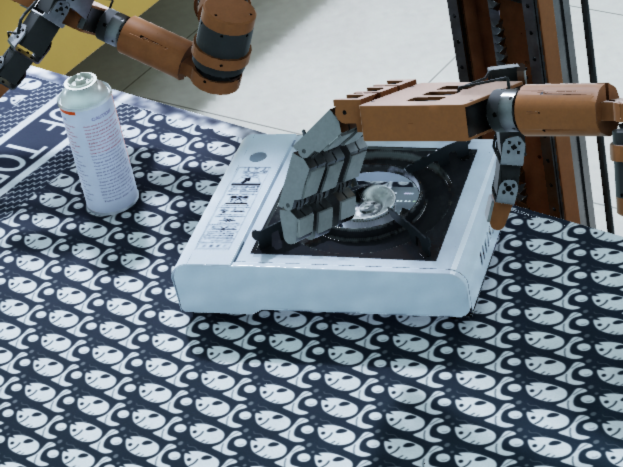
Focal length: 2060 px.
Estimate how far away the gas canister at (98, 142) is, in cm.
249.6
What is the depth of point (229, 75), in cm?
250.5
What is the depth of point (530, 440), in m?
2.060
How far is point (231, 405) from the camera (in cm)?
217.7
